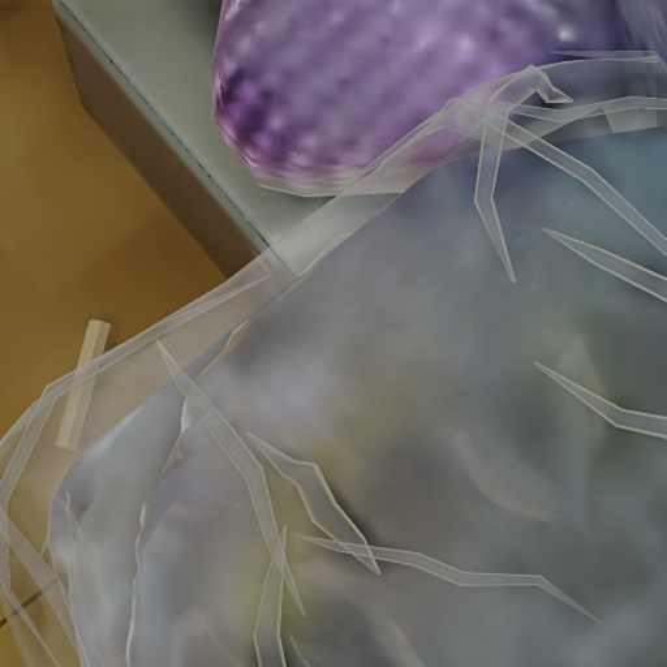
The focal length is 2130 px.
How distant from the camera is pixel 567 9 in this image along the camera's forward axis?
0.49m

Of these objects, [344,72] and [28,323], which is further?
[28,323]

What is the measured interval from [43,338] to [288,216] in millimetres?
128

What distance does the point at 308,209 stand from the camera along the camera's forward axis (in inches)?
21.40

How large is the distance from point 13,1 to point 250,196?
15.9cm

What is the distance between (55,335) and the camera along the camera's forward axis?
642mm

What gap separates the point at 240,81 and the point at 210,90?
0.06 metres

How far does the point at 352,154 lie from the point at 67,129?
0.613 ft

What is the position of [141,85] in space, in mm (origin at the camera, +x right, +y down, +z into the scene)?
(-49, -64, 550)

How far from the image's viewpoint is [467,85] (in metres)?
0.48

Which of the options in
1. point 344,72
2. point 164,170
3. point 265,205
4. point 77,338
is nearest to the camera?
point 344,72

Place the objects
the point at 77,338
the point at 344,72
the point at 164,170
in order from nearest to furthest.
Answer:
1. the point at 344,72
2. the point at 164,170
3. the point at 77,338

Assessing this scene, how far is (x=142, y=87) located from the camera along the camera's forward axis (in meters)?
0.55

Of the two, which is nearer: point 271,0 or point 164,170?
point 271,0

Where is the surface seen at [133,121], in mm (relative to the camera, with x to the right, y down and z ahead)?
(-55, -59, 590)

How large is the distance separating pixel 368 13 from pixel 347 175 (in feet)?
0.13

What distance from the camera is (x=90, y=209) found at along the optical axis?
2.135 ft

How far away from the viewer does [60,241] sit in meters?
0.65

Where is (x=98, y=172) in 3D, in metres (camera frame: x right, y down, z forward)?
(-0.072, -0.049, 0.653)

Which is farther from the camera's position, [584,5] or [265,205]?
[265,205]

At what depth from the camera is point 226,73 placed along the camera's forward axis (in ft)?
1.61

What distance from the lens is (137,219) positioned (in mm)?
650

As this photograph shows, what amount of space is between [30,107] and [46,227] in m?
0.04
